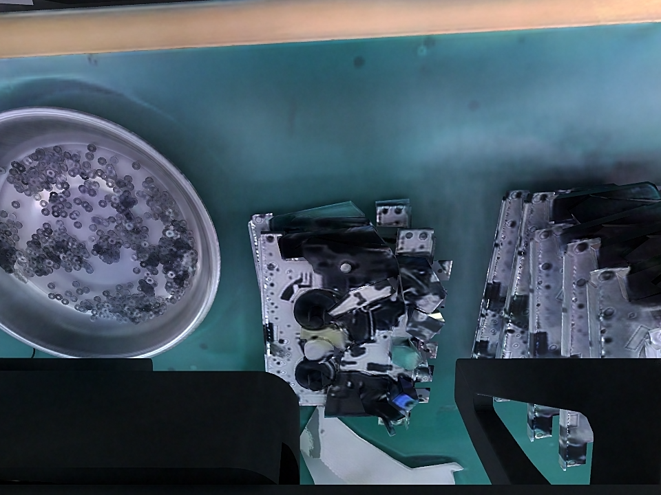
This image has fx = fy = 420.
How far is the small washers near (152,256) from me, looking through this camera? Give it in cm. 20.9 centimetres
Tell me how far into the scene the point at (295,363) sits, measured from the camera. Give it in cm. 22.0 centimetres
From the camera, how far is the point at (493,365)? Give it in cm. 11.3 centimetres
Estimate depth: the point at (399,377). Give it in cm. 22.3 centimetres
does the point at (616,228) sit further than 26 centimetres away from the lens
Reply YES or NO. NO
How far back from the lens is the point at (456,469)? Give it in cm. 29.3 centimetres
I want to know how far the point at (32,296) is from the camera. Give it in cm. 21.5 centimetres
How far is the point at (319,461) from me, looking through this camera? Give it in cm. 28.1 centimetres
